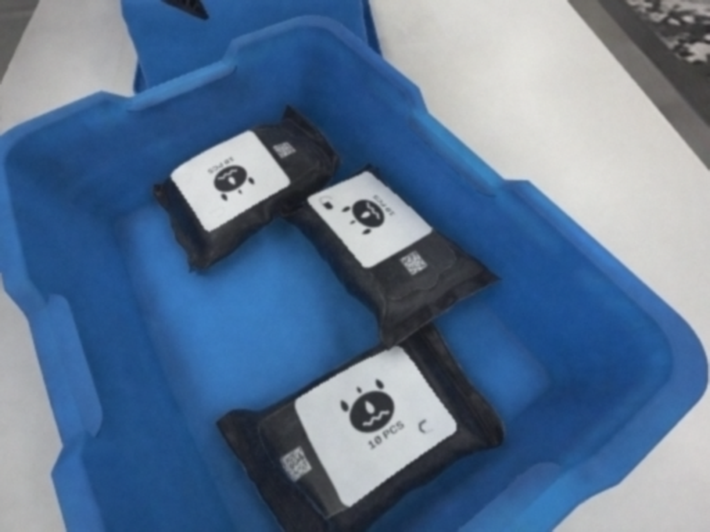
1. What's the depth to the spot at (x=258, y=341)? A rough figure will do. Tell me briefly.
It's about 9 inches away.
2. Depth of the black package at (x=400, y=248) from the viewer? A rough figure will do. Tell me briefly.
Looks like 9 inches.
3. Tell me the distance between the black package at (x=400, y=248) and the spot at (x=578, y=392). A rough figure will do. Tell me briefly.
Approximately 5 inches.
4. Where along the depth axis is the spot at (x=664, y=427), counting from the camera? A rough figure will do. Tell me briefly.
Depth: 5 inches.
5. The spot at (x=526, y=234) is how far from the camera? A rough figure will do. Tell me briefly.
8 inches, roughly.
6. Give me the depth of the spot at (x=502, y=212). A rough figure will do. Tell me briefly.
The camera is 8 inches from the spot at (x=502, y=212).
7. Does the spot at (x=265, y=21) lie farther from the camera than the spot at (x=578, y=392)? Reply YES or NO.
YES.
8. What's the spatial distance between the spot at (x=664, y=427) and the spot at (x=258, y=341)? A rough figure will do. Tell me briefly.
About 8 inches apart.
